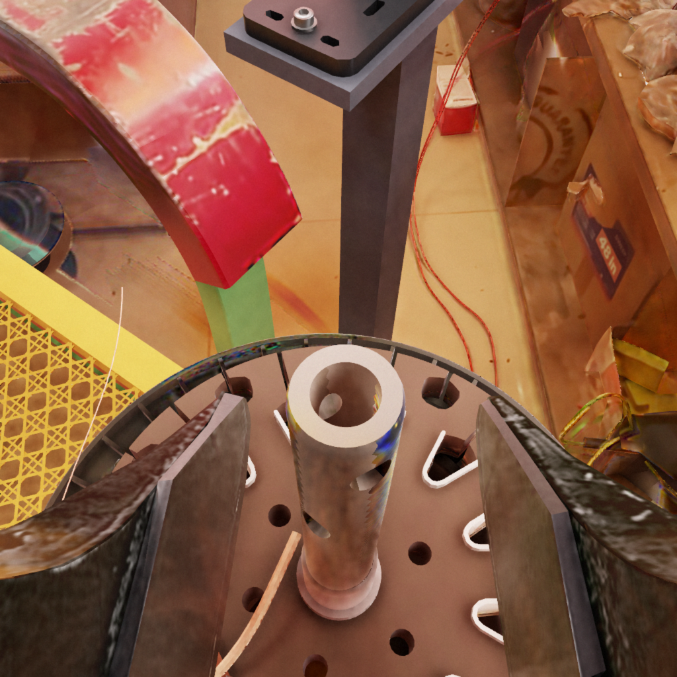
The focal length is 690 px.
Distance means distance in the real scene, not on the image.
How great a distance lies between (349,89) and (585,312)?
66.8 cm

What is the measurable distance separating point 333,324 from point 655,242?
439mm

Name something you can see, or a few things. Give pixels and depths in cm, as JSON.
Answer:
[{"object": "armchair", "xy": [100, 57], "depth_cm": 23.7}]

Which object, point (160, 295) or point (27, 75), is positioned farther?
point (160, 295)

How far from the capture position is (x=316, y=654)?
0.16 meters

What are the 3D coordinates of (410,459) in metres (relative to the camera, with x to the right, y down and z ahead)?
(0.019, 0.032, 0.182)

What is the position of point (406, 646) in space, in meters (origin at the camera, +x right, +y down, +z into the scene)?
(0.033, 0.150, 0.337)

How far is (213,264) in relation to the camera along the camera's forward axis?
0.27 meters

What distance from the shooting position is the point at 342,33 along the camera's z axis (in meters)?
0.34

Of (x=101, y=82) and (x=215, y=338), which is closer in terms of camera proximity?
(x=101, y=82)

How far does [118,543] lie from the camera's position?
0.276 ft

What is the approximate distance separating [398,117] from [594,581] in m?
0.41

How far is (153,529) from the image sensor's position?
9.4cm

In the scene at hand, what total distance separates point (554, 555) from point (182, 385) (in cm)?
14.0

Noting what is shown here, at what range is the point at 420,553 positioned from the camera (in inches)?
7.06

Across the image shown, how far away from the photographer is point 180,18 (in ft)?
3.86

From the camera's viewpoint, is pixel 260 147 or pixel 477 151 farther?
pixel 477 151

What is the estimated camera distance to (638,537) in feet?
0.26
